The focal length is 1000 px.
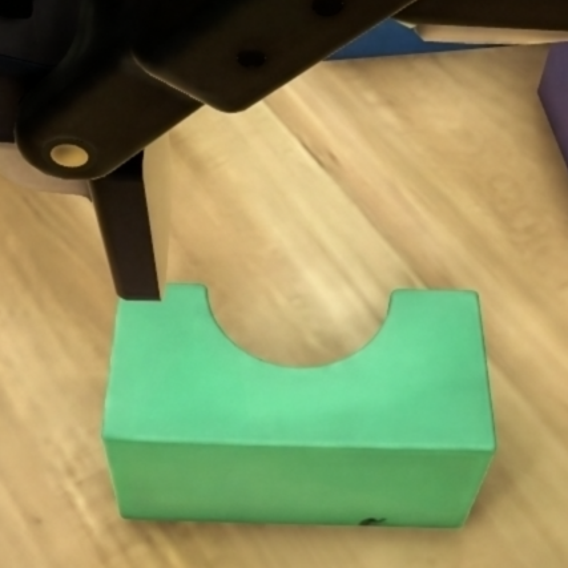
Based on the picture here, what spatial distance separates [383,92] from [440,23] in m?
0.21

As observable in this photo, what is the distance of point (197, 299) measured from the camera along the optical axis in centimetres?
20.7

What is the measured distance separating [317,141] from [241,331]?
0.07 metres

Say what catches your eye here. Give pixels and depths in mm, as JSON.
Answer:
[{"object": "small green notched block", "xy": [369, 414], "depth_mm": 191}]

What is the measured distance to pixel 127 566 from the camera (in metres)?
0.21

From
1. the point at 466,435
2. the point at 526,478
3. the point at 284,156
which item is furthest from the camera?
the point at 284,156

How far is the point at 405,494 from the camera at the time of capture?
8.02 inches

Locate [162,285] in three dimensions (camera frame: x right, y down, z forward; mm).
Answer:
(-18, 0, 148)

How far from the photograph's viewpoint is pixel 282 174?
0.28 metres

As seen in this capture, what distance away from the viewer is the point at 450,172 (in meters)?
0.28

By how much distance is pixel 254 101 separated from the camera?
9.3cm

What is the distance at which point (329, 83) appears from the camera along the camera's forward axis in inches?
11.88

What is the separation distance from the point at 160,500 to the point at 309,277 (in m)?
0.08

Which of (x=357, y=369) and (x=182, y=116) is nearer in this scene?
(x=182, y=116)

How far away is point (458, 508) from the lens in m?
0.21

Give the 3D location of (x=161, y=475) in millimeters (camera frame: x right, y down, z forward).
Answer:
(-24, 38, 198)

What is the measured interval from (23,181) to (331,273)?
0.468 ft

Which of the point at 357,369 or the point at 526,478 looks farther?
the point at 526,478
